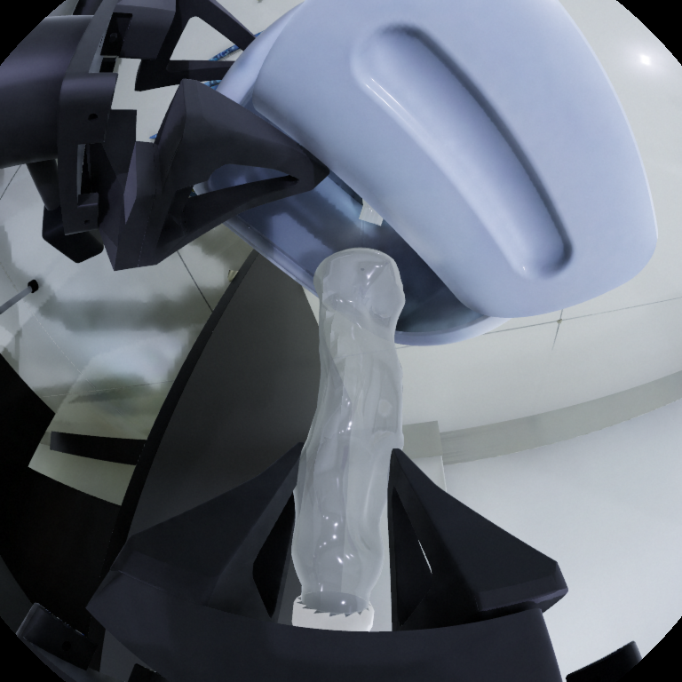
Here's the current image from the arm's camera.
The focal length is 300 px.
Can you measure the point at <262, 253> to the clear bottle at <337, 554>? 0.159 m
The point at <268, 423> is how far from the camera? 0.278 m
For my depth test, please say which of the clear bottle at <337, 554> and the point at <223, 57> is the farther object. the point at <223, 57>
